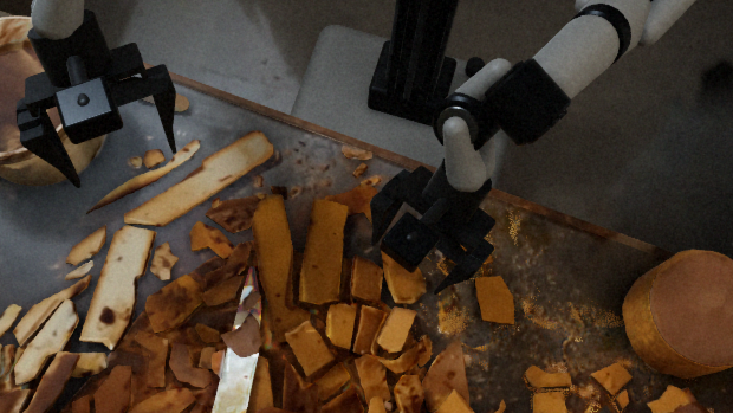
point <135, 150> distance from lens - 94.0 centimeters
Euclidean the long golden-brown bar at <271, 215>–the brown cylindrical block at <706, 301> - 48.9 centimeters
the wide golden-brown bar at <322, 268> or point <362, 72> in front - the wide golden-brown bar at <322, 268>
range delta the pale bar at <181, 193> minus point <60, 110> - 32.9 centimeters
depth to point <251, 56> - 191.1 centimeters
the long golden-brown bar at <271, 215> camera distance - 89.3 centimeters
front-most of point <315, 5>, the long blade at <226, 399> - the long blade at <226, 399>
